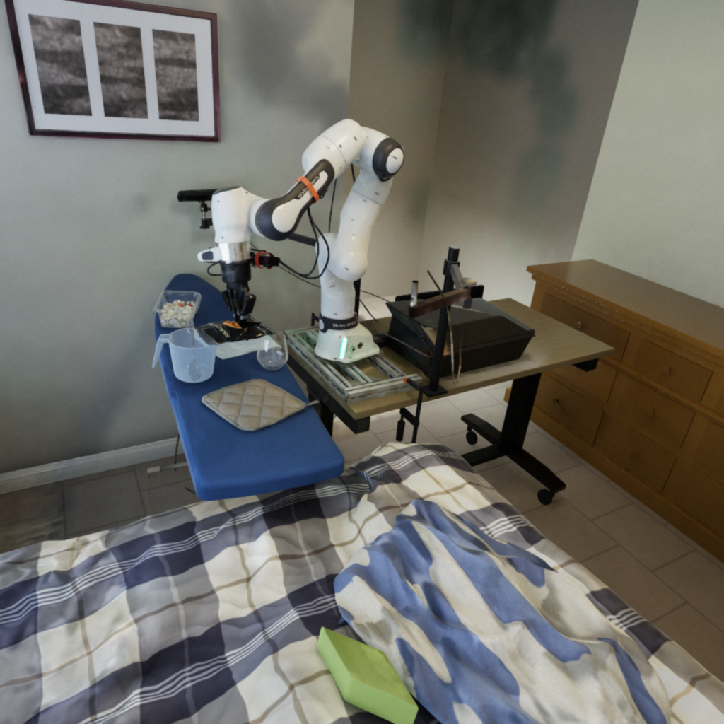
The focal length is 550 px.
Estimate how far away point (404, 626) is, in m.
1.025
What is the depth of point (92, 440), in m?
2.437
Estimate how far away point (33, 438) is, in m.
2.308
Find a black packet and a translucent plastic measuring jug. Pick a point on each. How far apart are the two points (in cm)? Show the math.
Black packet: at (236, 334), depth ~ 140.4 cm
Translucent plastic measuring jug: at (194, 365), depth ~ 147.3 cm
Difference across the image ~ 15.2 cm
Depth difference = 147.3 - 140.4 = 6.9 cm
Straight-line distance = sqrt(difference across the image**2 + depth difference**2) = sqrt(15.2**2 + 6.9**2) = 16.7 cm
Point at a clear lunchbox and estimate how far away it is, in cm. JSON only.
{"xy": [165, 297], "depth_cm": 189.8}
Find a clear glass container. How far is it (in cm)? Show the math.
Location: (273, 351)
Edges: (257, 350), (287, 350)
Span in pixels = 287 - 257 = 30 px
Real span ~ 8.9 cm
Depth = focal length * real span / span in pixels = 550 * 8.9 / 30 = 163.2 cm
